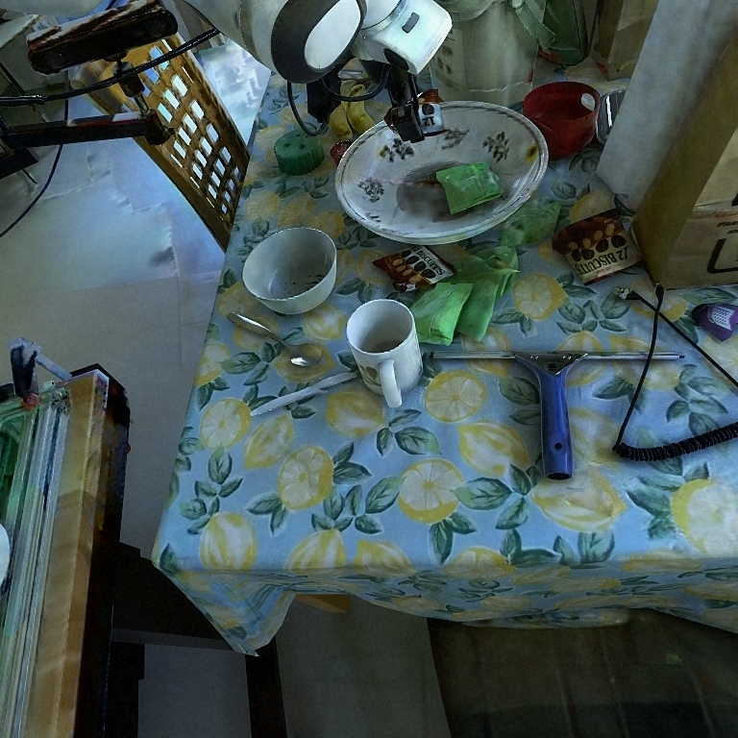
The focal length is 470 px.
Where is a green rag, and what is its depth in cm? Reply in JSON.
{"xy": [488, 281], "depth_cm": 63.5}
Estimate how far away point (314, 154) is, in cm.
90.1
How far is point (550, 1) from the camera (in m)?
0.789
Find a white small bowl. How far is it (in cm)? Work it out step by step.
Position in the image: (282, 261)
Edge pixels: (241, 270), (336, 270)
Apparent span = 336 − 241 = 95 px
Real span ≈ 14.8 cm
Distance = focal length × real span / apparent span = 470 × 14.8 / 95 = 73.2 cm
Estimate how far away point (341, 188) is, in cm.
76.4
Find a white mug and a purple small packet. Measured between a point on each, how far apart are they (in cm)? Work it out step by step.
White mug: at (397, 361), depth ≈ 55.6 cm
Purple small packet: at (713, 321), depth ≈ 57.1 cm
Gap across the image ≈ 38.6 cm
Depth gap = 57.1 − 55.6 = 1.5 cm
Distance = √(gap across the image² + depth gap²) = √(38.6² + 1.5²) = 38.6 cm
